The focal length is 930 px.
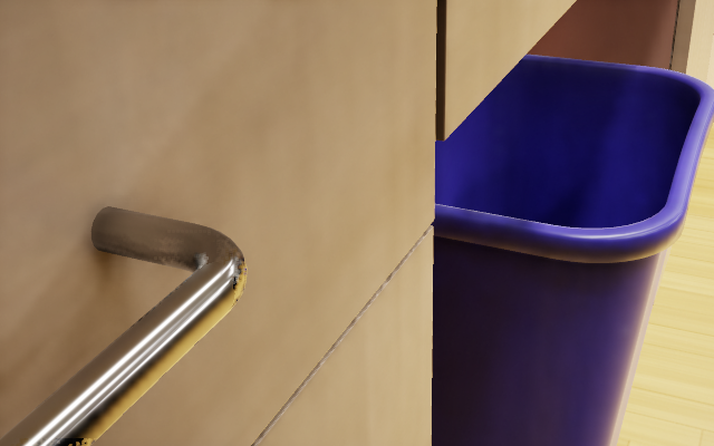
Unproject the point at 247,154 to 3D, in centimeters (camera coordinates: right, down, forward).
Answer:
(-2.4, -1.5, 20.1)

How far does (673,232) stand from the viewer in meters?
0.659

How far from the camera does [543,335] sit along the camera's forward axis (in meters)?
0.702

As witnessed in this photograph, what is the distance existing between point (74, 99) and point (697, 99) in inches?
32.75

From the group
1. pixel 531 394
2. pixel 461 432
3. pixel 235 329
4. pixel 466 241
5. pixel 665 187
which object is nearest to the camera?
pixel 235 329

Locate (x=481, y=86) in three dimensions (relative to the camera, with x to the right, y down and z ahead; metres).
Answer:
(0.047, -0.052, 0.355)

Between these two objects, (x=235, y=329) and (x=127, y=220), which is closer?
(x=127, y=220)

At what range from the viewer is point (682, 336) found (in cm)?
141.1

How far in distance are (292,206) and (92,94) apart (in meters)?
0.081

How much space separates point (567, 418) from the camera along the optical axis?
741 mm

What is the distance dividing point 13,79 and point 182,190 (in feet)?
0.164

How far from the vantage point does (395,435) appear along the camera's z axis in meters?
0.331

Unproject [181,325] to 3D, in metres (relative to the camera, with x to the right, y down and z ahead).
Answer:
(-0.024, 0.014, 0.130)

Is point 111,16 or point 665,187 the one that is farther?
point 665,187

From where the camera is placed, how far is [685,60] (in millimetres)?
1164

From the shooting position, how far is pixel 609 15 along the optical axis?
1176mm

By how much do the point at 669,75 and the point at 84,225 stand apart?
2.836ft

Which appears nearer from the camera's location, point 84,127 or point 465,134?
point 84,127

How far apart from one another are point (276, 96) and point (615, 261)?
482 millimetres

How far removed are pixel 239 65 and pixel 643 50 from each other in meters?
1.075

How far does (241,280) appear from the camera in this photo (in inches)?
5.62

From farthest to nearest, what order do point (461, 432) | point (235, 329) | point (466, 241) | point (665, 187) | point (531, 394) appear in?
point (665, 187) → point (461, 432) → point (531, 394) → point (466, 241) → point (235, 329)

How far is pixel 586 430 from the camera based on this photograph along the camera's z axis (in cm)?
75.4
